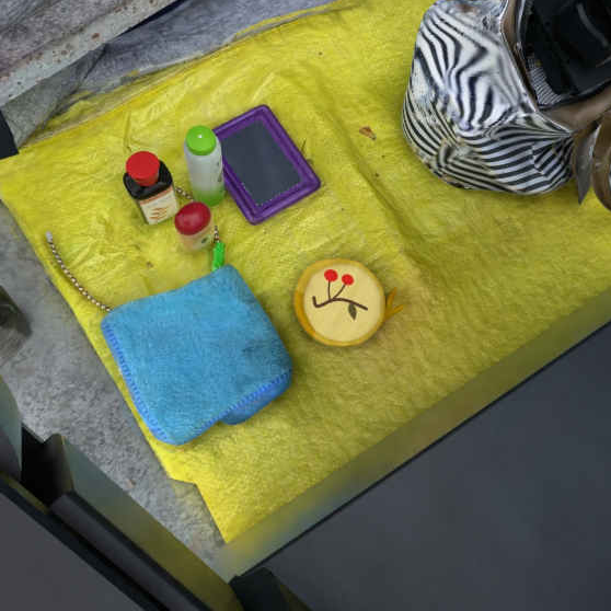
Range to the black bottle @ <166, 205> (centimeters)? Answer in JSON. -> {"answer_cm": 62.7}
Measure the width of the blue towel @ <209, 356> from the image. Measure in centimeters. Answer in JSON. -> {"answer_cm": 14.4}
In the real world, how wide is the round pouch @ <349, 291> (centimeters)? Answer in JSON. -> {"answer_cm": 9.4}
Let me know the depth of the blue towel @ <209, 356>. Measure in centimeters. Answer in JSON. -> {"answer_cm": 59.2}
